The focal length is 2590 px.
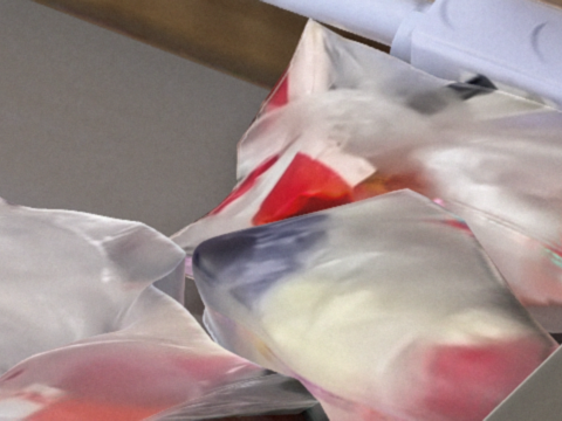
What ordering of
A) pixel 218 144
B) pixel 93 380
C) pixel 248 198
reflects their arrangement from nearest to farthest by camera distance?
pixel 93 380 → pixel 248 198 → pixel 218 144

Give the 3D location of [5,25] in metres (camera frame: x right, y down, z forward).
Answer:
(-0.142, -0.096, 1.335)

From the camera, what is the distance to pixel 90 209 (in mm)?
1242

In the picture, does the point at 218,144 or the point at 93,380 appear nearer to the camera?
the point at 93,380

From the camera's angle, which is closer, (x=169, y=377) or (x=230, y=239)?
(x=169, y=377)

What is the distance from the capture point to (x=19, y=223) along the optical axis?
3.710 ft

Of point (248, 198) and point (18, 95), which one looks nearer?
point (248, 198)

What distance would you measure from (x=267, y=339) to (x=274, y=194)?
13.1cm

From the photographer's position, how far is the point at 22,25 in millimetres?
1335

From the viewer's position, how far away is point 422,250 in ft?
3.59

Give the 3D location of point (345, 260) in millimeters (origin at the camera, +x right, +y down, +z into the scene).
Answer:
(27, 21, 1084)

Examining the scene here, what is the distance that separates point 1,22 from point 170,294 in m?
0.29

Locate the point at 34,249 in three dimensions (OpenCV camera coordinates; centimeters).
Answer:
(-10.6, 1.7, 111.7)

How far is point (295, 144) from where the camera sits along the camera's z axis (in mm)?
1214

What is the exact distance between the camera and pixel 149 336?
3.421 feet

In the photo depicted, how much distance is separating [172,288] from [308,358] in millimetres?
74

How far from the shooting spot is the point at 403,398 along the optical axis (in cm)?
105.3

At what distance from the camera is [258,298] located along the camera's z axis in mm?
1076

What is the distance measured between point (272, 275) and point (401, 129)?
0.12m

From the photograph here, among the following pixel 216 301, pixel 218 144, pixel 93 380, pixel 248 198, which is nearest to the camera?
pixel 93 380

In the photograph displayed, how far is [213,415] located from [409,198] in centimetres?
19.8

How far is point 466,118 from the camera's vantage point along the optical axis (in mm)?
1174
